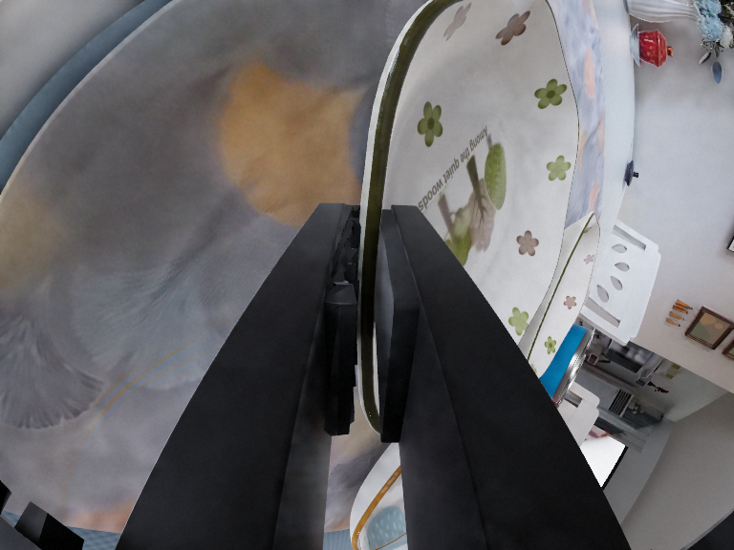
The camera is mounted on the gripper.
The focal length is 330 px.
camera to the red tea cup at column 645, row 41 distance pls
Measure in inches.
roughly 16.2 inches
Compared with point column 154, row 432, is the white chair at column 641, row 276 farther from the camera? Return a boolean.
true
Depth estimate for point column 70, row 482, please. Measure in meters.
roughly 0.065 meters
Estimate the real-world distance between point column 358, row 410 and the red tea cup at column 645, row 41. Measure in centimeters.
roughly 91.9 centimeters
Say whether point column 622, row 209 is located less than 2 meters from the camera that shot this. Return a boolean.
true
